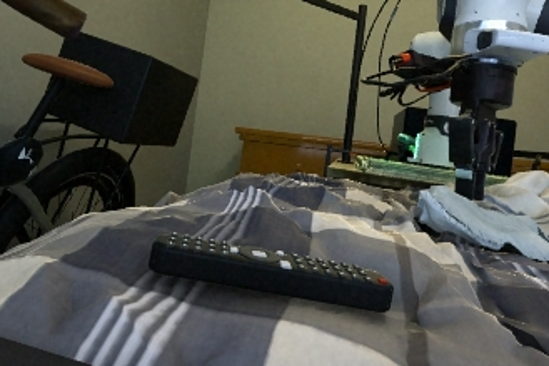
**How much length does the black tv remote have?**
approx. 16.6 centimetres

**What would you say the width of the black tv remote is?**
approx. 2.7 centimetres

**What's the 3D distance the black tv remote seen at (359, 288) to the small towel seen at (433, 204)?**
approx. 27.5 centimetres

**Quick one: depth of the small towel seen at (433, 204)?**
approx. 52.8 centimetres

